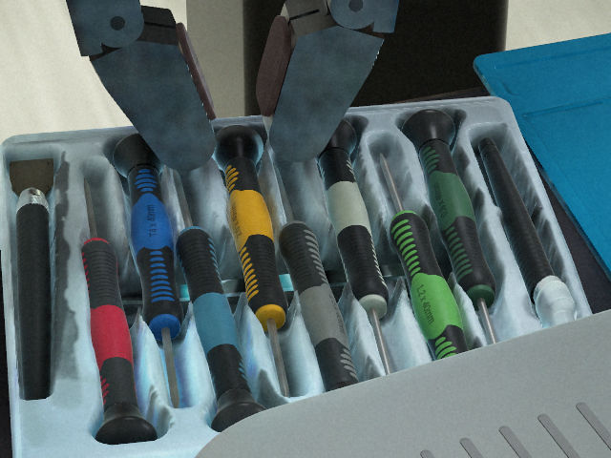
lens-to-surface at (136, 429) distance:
28 in
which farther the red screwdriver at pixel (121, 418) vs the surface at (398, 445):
The red screwdriver at pixel (121, 418)
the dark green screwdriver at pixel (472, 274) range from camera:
30 in
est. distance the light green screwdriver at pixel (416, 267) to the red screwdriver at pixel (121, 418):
5 in
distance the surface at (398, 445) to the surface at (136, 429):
13 in
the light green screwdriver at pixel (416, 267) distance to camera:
30 in
